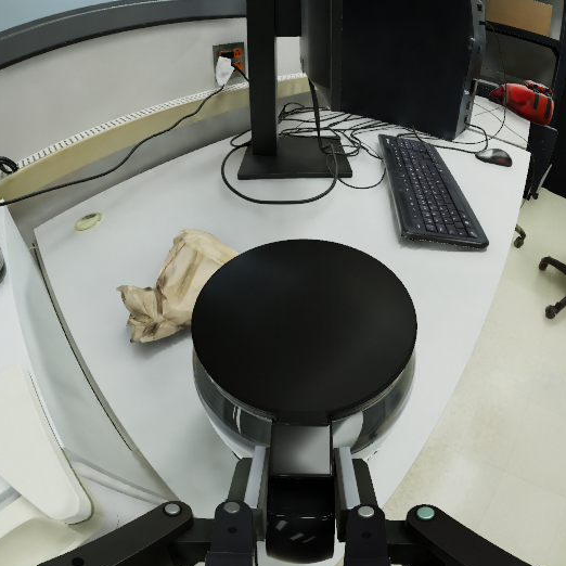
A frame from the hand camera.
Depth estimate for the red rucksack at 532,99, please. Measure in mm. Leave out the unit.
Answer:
1025
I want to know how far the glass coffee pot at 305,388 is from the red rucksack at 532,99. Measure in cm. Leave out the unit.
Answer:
179
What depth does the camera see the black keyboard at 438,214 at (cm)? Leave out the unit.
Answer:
47
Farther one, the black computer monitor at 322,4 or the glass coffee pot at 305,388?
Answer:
black computer monitor
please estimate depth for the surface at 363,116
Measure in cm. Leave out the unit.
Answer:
94
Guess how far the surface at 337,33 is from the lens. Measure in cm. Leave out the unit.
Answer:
30
